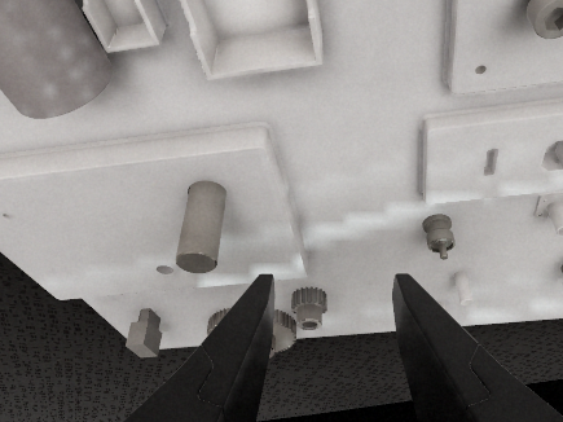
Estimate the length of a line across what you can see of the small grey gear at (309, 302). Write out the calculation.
Actual span ≈ 2.6 cm
Edge pixels: (309, 288), (309, 329)
Span in pixels = 329 - 288 = 41 px
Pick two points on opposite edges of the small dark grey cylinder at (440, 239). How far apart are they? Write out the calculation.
Actual span ≈ 2.3 cm
Edge pixels: (434, 215), (446, 258)
Span in pixels = √((446 - 434)² + (258 - 215)²) = 45 px
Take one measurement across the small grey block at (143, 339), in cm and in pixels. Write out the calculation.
Actual span ≈ 3.2 cm
Edge pixels: (140, 357), (150, 308)
Span in pixels = √((150 - 140)² + (357 - 308)²) = 50 px
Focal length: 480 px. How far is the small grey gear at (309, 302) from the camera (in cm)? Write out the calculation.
Depth = focal length × actual span / span in pixels = 480 × 2.6 / 41 = 30.4 cm
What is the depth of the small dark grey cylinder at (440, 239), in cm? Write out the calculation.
Depth = focal length × actual span / span in pixels = 480 × 2.3 / 45 = 24.5 cm
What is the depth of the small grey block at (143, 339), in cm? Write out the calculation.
Depth = focal length × actual span / span in pixels = 480 × 3.2 / 50 = 30.7 cm
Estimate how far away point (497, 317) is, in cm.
34.3
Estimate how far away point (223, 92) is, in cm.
18.7
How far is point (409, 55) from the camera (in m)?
0.175
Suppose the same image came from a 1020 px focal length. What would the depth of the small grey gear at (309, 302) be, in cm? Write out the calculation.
Depth = focal length × actual span / span in pixels = 1020 × 2.6 / 41 = 64.7 cm
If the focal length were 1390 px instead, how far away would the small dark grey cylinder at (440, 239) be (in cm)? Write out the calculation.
Depth = focal length × actual span / span in pixels = 1390 × 2.3 / 45 = 71.0 cm
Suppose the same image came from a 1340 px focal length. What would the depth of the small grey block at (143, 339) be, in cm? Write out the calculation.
Depth = focal length × actual span / span in pixels = 1340 × 3.2 / 50 = 85.8 cm
